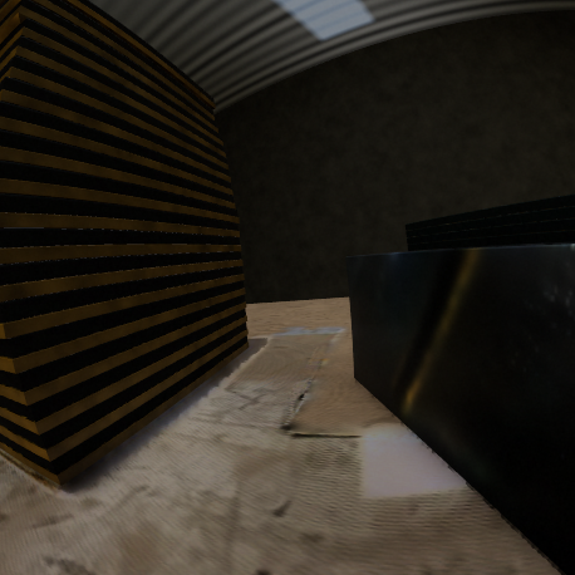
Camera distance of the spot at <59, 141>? Estimated at 9.6cm.
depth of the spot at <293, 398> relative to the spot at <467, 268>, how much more 8.8cm more distance.
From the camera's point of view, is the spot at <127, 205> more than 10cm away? Yes
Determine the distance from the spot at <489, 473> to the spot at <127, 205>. About 18.0cm, straight-line.
